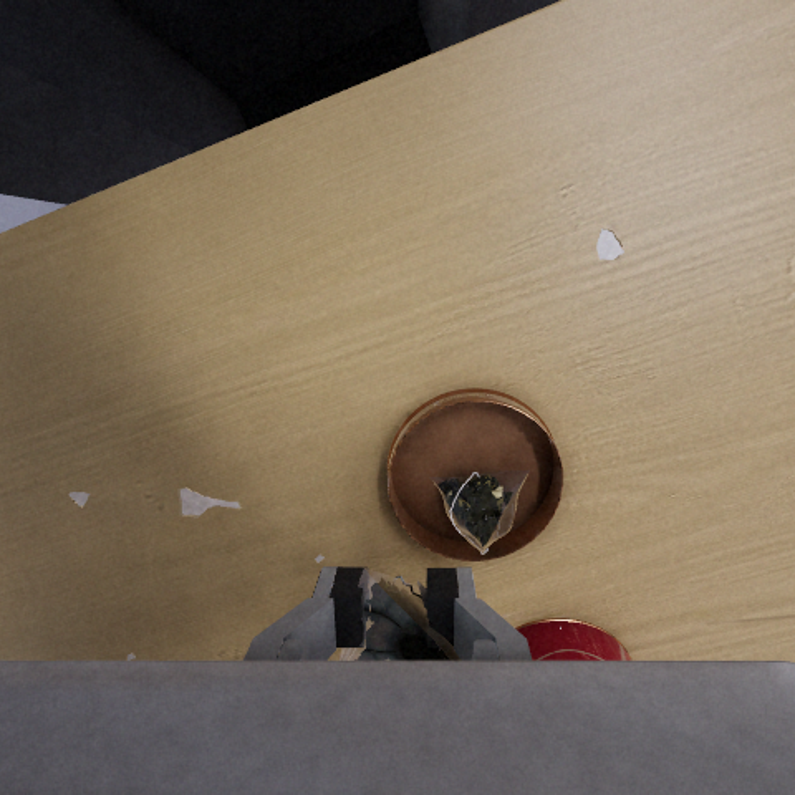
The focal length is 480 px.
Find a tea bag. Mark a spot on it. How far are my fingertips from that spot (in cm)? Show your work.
Where the fingertips would meet: at (398, 582), depth ≈ 16.0 cm
Tea bag: at (496, 505), depth ≈ 23.7 cm
Forward = object depth − fingertip depth = 23.7 − 16.0 = 7.7 cm
Right of the fingertips ≈ 4.4 cm
Down from the fingertips ≈ -0.8 cm
Straight-line distance = √(forward² + right² + down²) = √(7.7² + 4.4² + (-0.8)²) = 8.9 cm
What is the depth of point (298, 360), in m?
0.247
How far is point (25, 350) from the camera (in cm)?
24.6
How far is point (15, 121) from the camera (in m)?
0.334
